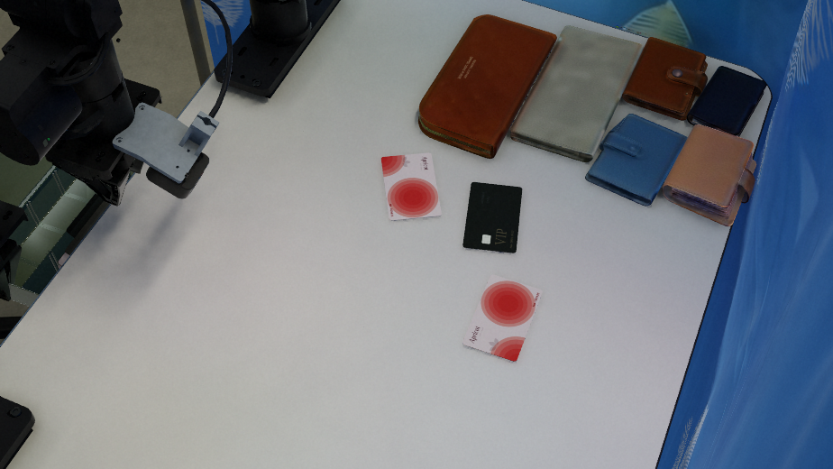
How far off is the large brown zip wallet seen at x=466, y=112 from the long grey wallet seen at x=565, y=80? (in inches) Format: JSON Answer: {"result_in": 5.0}
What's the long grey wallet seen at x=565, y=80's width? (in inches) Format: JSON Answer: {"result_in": 3.9}
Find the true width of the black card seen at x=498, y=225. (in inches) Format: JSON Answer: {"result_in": 2.1}
